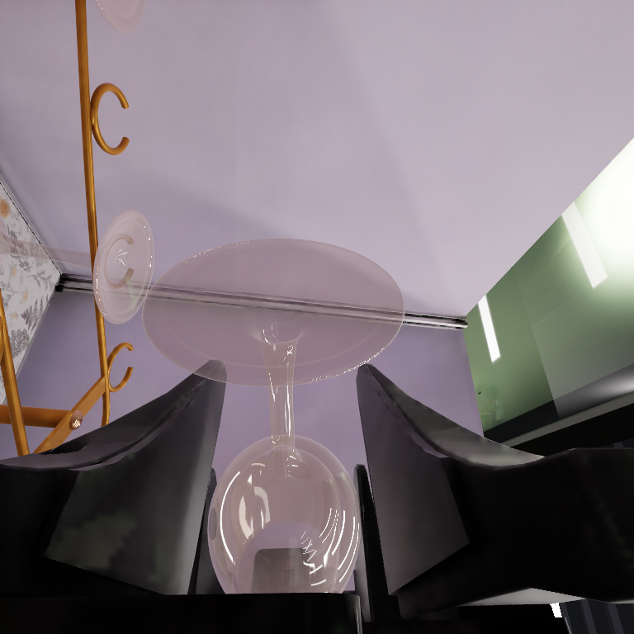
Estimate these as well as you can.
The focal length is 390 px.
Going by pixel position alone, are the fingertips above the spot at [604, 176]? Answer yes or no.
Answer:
no
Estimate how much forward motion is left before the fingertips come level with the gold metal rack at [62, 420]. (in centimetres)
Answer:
1.0
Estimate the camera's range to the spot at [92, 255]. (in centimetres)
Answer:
21.7
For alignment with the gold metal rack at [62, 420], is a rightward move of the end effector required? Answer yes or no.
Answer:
no
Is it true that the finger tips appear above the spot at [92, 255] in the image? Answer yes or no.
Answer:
no
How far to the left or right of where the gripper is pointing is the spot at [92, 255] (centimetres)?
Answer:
left by 11.5
